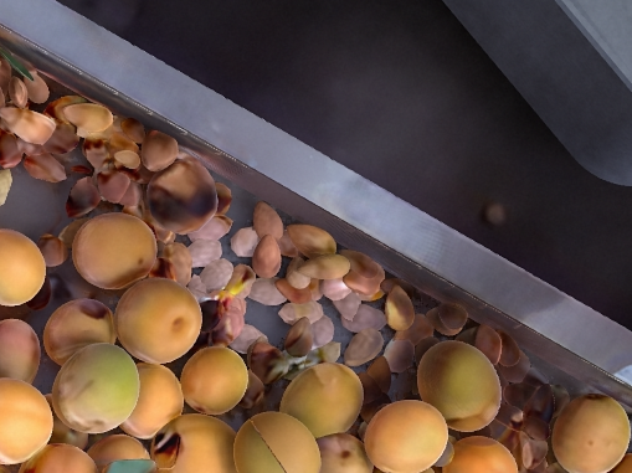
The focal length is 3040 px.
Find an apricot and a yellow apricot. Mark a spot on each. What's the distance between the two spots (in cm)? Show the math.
Apricot: pixel (340, 400), depth ~ 152.4 cm
Yellow apricot: pixel (289, 454), depth ~ 149.6 cm
Gap in the image plane ~ 3.7 cm
Depth gap = 152.4 - 149.6 = 2.8 cm
Straight-line distance = sqrt(gap in the image plane**2 + depth gap**2) = sqrt(3.7**2 + 2.8**2) = 4.6 cm
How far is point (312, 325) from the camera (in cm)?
156.6
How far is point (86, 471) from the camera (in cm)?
149.4
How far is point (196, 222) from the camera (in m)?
1.549
